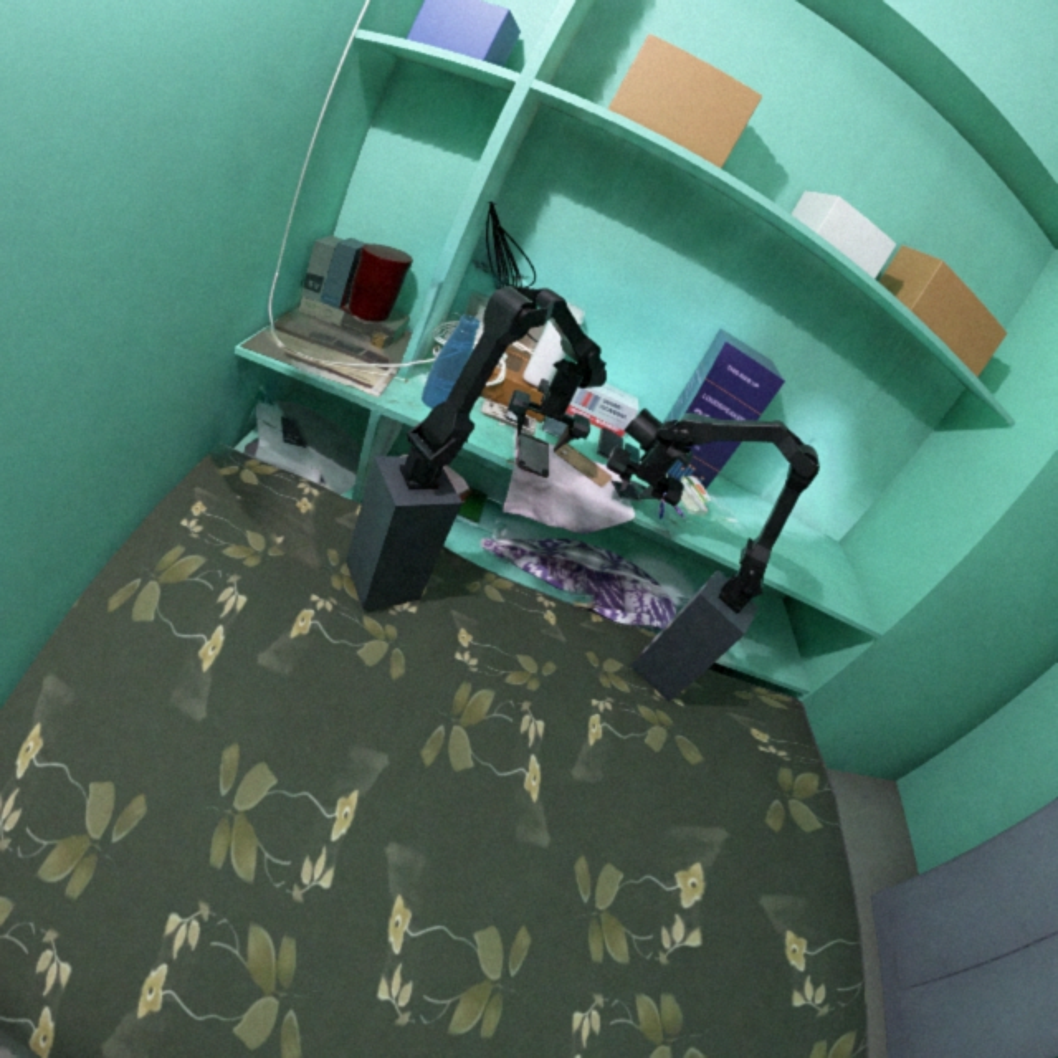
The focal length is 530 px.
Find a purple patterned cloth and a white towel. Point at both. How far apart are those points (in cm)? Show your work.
Purple patterned cloth: at (566, 571), depth ≈ 146.5 cm
White towel: at (571, 491), depth ≈ 121.5 cm
Offset in the image plane ≈ 20.3 cm
Depth offset = 146.5 - 121.5 = 25.0 cm
Straight-line distance = √(offset in the image plane² + depth offset²) = √(20.3² + 25.0²) = 32.2 cm
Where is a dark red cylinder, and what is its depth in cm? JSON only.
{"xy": [374, 270], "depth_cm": 121.1}
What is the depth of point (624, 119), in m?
0.842
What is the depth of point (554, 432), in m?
1.368
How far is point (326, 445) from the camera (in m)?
1.423
